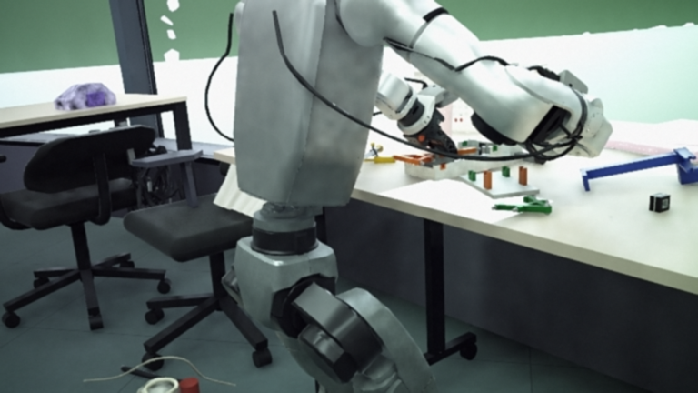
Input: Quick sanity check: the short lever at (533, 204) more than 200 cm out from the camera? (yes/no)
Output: no
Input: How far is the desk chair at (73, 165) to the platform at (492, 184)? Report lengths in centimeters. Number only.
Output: 173
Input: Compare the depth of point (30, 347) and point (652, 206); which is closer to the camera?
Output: point (652, 206)
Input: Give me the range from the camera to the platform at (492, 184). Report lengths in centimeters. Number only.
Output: 95
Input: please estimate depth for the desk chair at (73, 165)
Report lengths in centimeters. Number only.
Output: 220
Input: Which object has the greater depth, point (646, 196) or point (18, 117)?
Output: point (18, 117)
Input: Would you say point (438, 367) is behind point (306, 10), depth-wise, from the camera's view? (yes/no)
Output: yes
